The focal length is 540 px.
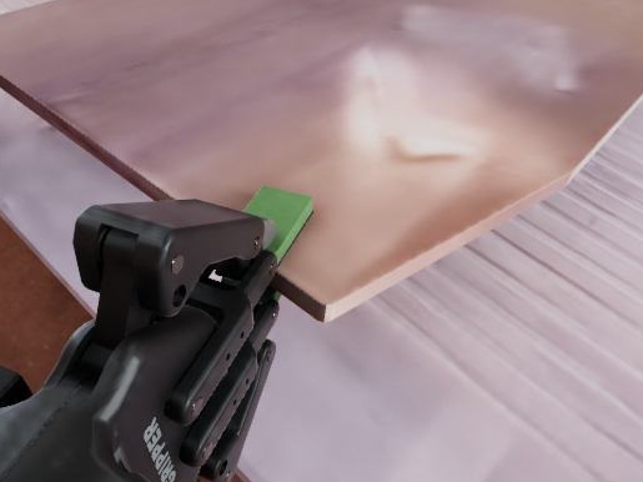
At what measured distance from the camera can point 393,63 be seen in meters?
0.335

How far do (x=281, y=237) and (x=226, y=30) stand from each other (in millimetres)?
207

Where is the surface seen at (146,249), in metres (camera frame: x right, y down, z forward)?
(-0.041, 0.002, 0.124)

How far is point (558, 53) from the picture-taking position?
0.363 m

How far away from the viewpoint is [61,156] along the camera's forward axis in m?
0.392

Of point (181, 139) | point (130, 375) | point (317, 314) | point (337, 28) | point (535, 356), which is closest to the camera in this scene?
point (130, 375)

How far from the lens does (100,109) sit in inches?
10.72

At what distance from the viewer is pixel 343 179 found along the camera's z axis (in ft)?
0.806

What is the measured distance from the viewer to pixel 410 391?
11.82 inches

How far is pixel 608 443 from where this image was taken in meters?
0.289

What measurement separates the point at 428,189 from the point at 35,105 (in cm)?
20.6

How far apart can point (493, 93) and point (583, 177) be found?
12.9cm

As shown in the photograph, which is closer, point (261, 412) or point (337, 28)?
point (261, 412)

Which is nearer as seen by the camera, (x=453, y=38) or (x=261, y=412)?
(x=261, y=412)

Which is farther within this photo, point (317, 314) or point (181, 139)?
point (181, 139)

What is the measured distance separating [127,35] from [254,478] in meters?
0.272

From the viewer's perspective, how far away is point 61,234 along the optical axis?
0.352 meters

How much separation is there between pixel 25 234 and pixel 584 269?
36.4 centimetres

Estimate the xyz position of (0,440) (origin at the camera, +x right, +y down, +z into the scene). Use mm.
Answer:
(-71, 44, 117)

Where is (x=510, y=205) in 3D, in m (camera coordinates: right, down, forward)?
(0.083, -0.016, 0.242)

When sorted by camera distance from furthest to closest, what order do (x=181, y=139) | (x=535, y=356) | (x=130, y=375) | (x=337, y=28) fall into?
(x=337, y=28) → (x=535, y=356) → (x=181, y=139) → (x=130, y=375)

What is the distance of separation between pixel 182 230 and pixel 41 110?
0.195m

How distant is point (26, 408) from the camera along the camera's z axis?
4.82 inches
